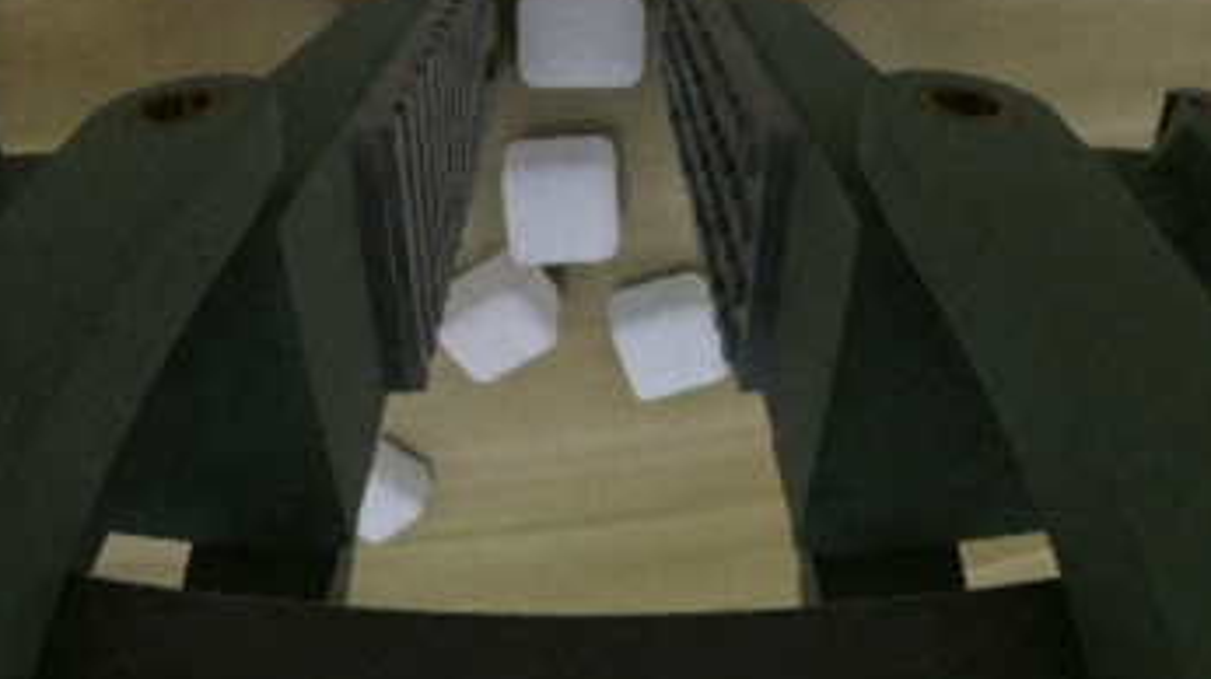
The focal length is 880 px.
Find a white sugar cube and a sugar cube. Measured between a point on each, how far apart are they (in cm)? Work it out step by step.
White sugar cube: pixel (586, 33), depth ≈ 10.8 cm
Sugar cube: pixel (554, 211), depth ≈ 12.3 cm
Gap in the image plane ≈ 2.2 cm
Depth gap = 12.3 - 10.8 = 1.5 cm
Straight-line distance = √(gap in the image plane² + depth gap²) = √(2.2² + 1.5²) = 2.7 cm
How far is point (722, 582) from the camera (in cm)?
18.5
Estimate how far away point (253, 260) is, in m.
0.042
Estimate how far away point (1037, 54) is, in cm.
12.5
